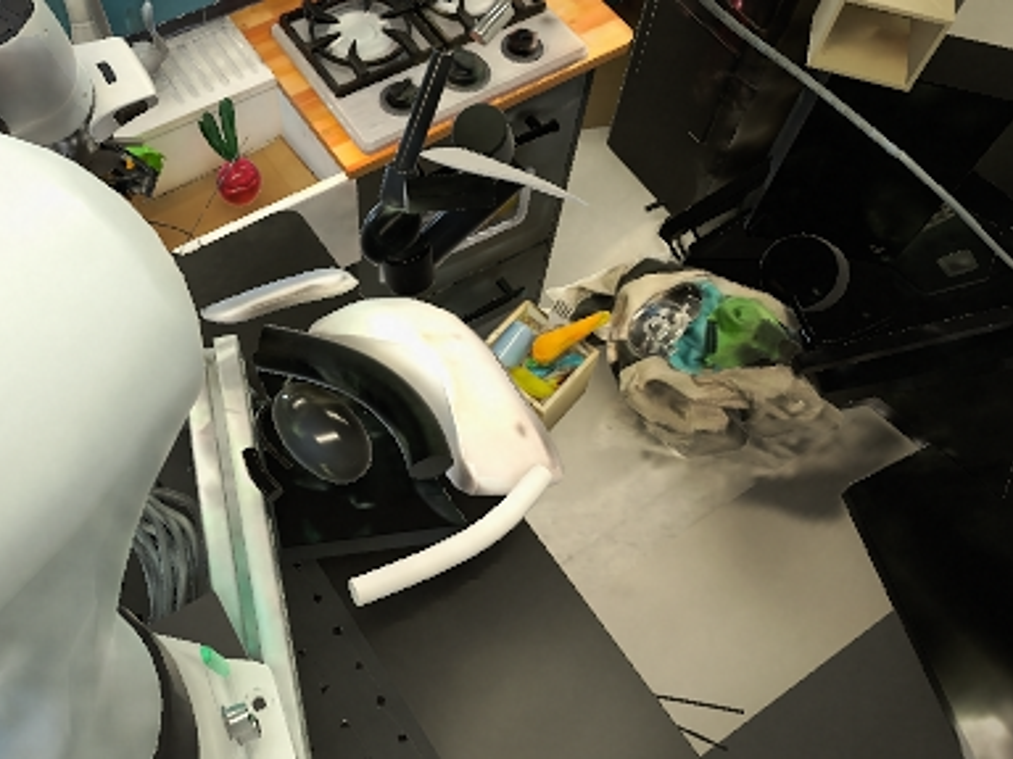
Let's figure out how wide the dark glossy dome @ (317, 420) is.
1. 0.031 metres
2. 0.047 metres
2.
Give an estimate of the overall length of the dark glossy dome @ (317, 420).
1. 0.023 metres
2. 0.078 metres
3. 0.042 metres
2.
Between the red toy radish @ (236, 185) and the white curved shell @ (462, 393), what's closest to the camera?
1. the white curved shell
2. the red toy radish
1.
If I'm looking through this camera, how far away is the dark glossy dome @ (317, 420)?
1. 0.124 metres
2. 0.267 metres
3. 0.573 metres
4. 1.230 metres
3.
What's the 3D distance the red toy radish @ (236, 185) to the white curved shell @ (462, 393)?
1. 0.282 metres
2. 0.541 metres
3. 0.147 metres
2.
